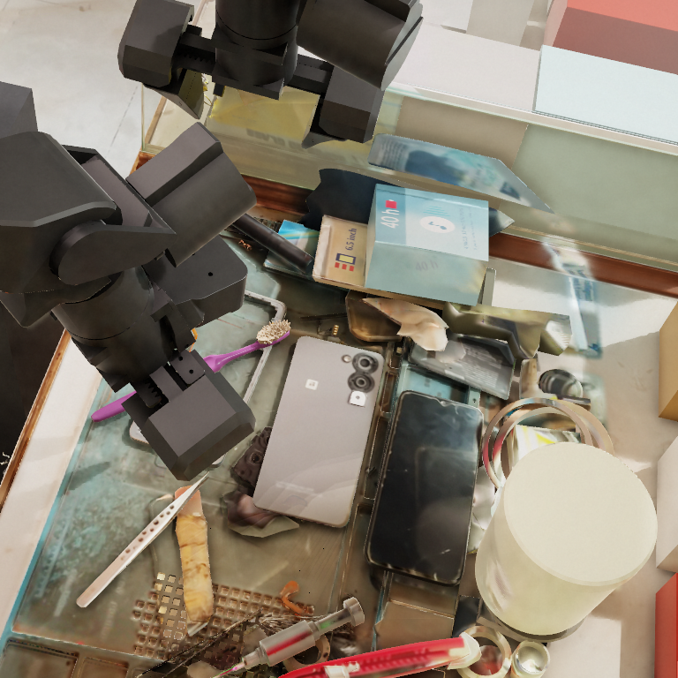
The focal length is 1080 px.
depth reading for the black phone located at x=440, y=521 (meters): 0.785
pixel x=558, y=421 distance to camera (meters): 0.852
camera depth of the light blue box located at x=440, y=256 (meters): 0.841
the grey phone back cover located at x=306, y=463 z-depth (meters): 0.811
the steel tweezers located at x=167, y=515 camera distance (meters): 0.770
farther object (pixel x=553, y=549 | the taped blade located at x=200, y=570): taped blade located at x=200, y=570
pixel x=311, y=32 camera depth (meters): 0.651
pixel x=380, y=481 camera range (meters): 0.799
